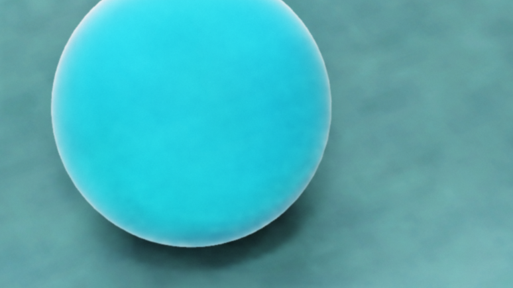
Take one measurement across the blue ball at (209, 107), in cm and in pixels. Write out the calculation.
Physical span ≈ 6.3 cm
Opposite edges: (51, 107), (331, 107)
Apparent span = 331 − 51 = 280 px
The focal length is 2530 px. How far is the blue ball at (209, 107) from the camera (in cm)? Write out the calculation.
Depth = focal length × physical span ÷ apparent span = 2530 × 6.3 ÷ 280 = 56.9 cm
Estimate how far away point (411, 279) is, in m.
0.589
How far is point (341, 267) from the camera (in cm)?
59.1
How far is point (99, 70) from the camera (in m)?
0.559
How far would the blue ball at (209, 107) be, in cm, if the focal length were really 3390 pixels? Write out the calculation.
Depth = focal length × physical span ÷ apparent span = 3390 × 6.3 ÷ 280 = 76.3 cm
